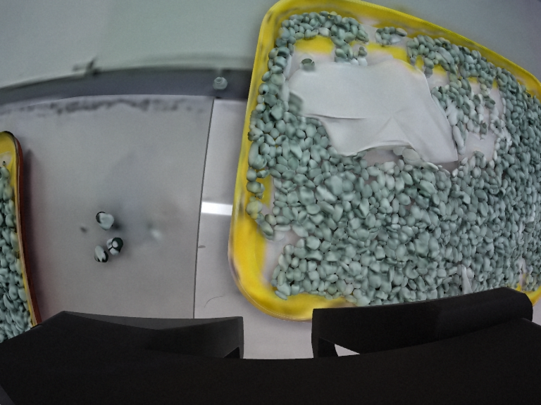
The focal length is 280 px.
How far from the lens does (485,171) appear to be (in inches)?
6.11

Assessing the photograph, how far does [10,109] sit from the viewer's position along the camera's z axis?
15.5cm

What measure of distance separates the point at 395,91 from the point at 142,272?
0.188 metres

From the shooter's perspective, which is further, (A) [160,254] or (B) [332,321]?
(A) [160,254]

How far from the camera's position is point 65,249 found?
0.154 meters

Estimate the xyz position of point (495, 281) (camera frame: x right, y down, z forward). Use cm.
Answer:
(15.9, 5.6, 14.7)

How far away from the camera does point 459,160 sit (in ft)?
0.527

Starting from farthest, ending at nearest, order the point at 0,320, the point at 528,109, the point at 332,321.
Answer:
the point at 528,109 → the point at 0,320 → the point at 332,321

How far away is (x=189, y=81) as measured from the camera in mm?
160

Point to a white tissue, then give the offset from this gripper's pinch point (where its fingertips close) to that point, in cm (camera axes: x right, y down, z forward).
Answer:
(387, 111), offset (6.4, -10.0, 4.5)

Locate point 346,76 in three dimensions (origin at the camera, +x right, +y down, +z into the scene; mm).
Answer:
(45, -75, 151)

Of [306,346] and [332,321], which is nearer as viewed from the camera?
[332,321]

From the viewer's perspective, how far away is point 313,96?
0.149 metres

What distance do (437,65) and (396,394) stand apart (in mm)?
215

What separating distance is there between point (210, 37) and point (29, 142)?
15.7 centimetres

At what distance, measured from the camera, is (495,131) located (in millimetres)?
159

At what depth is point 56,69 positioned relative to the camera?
15.7 cm
